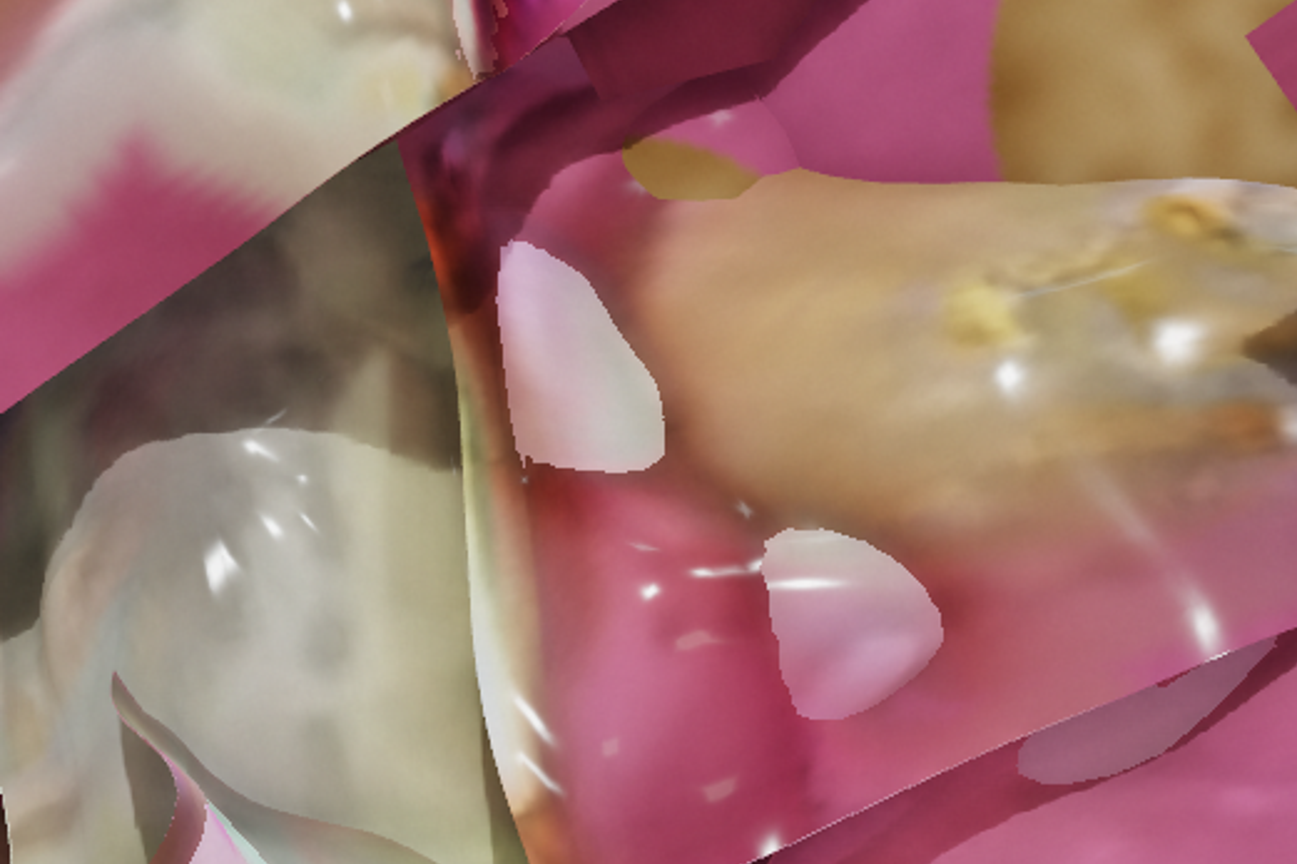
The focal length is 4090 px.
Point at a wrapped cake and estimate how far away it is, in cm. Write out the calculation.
Pixel: (1231, 434)
Opposite edges: (465, 526), (1296, 189)
Size in the image = sqrt((1296 - 465)**2 + (526 - 189)**2) = 897 px
Physical size ~ 7.2 cm
Distance = focal length * physical size / size in the image = 4090 * 7.2 / 897 = 32.8 cm
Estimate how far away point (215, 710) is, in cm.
32.2
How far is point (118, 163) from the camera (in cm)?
31.9
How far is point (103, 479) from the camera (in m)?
0.330
